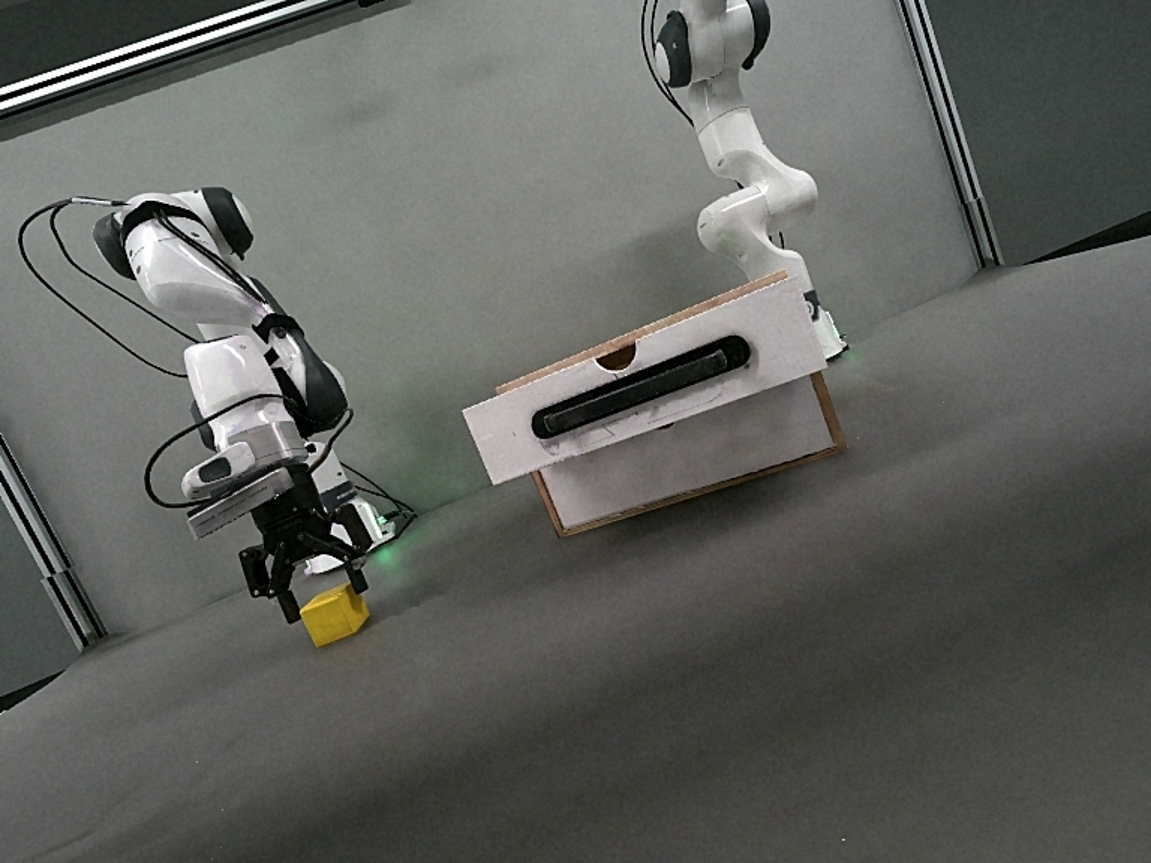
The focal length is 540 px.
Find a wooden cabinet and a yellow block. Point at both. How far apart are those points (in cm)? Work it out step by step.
Wooden cabinet: at (736, 424), depth ≈ 59.4 cm
Yellow block: at (339, 615), depth ≈ 62.0 cm
Gap in the image plane ≈ 50.1 cm
Depth gap = 62.0 − 59.4 = 2.6 cm
Straight-line distance = √(gap in the image plane² + depth gap²) = √(50.1² + 2.6²) = 50.2 cm
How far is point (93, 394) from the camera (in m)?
1.20
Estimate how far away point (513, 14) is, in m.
1.25
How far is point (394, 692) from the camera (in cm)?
44.1
